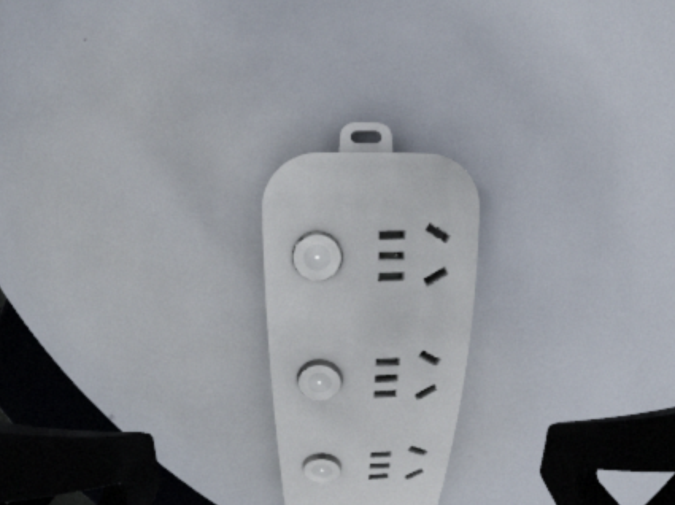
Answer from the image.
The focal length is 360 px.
[request] Less than 20 centimetres from the camera: is that where the white power strip at x=393, y=416 is? True or false?
[reply] true
[request] Please compute the straight-line distance between the white power strip at x=393, y=416 and the spot at x=543, y=493. Measure in cm.
[reply] about 16.0 centimetres
[request] how about the spot at x=245, y=486, is it farther than 10 centimetres from the camera
True or false?
[reply] true
[request] The spot at x=674, y=224 is less than 10 centimetres from camera, true? True or false?
[reply] false
[request] Could you figure out which of the spot at x=543, y=493 and the spot at x=632, y=77 is farther away?
[reply] the spot at x=543, y=493
[request] Depth of the spot at x=104, y=469 from the viewer (cm)?
[reply] about 4.5 centimetres
[request] Checking: how far is the spot at x=580, y=283 from my camera right now (cm)?
[reply] about 14.2 centimetres
